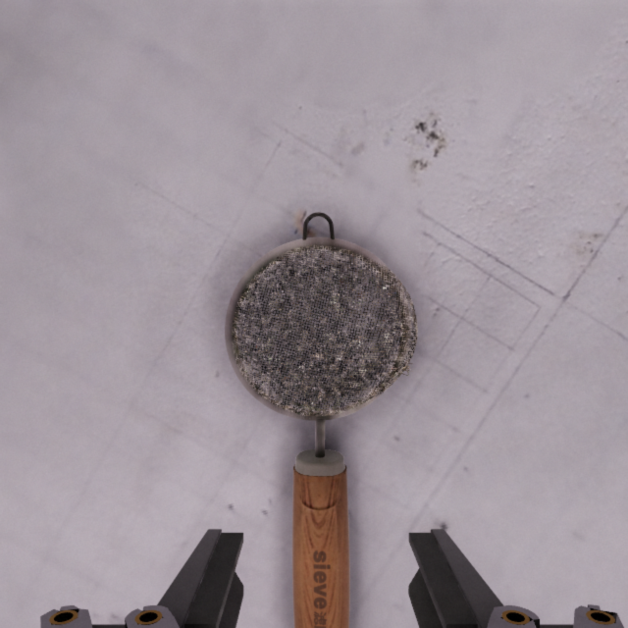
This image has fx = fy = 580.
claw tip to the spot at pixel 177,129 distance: 160 mm
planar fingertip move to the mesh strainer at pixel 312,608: 5 mm left / 33 mm down
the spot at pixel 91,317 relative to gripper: 90 mm left / 82 mm up / 26 mm forward
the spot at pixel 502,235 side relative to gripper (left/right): right
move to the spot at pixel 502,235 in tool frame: 67 mm right / 113 mm up / 20 mm forward
